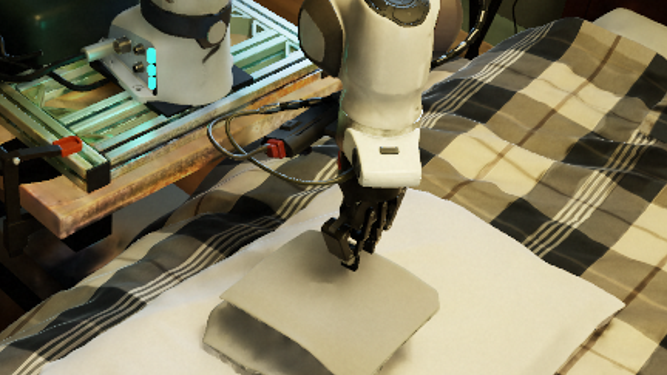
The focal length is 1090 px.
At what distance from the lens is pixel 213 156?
160.0 centimetres

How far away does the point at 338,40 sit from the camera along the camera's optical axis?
3.691 feet

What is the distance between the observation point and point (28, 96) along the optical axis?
154.9cm

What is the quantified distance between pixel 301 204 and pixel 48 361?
477mm

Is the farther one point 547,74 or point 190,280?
point 547,74

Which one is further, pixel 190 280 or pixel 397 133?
pixel 190 280

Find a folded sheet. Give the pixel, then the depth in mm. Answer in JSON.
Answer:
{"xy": [374, 312], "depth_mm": 1229}

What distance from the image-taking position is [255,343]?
127.2 centimetres

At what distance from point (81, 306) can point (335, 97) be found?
0.461 metres

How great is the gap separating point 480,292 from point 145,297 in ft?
1.430

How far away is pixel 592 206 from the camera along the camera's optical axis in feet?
5.757

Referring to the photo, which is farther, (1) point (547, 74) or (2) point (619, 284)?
(1) point (547, 74)

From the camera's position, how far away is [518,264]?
1.459 meters

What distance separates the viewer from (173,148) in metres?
1.553

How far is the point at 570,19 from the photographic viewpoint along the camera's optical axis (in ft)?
7.014

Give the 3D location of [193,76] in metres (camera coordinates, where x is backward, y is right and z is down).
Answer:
(-1.557, -0.199, -0.158)

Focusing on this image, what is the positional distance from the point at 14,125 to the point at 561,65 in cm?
103.0

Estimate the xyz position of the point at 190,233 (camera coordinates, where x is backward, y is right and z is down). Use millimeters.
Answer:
(-1550, -204, 66)
